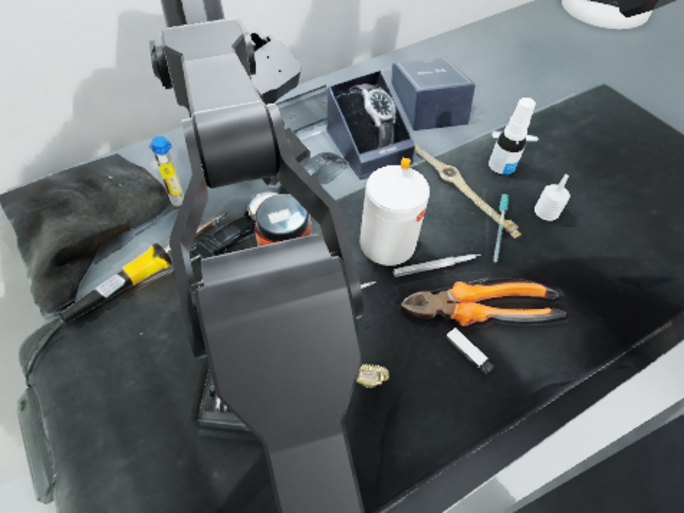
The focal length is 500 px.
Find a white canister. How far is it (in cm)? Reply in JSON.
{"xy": [393, 240], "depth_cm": 53.2}
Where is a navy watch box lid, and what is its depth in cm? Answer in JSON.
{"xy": [431, 101], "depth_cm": 68.9}
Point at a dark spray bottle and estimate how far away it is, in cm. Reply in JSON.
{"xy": [503, 147], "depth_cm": 62.3}
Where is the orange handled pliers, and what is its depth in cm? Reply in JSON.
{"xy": [447, 303], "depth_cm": 52.5}
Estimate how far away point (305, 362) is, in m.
0.226
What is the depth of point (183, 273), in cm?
23.1
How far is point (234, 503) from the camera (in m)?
0.423
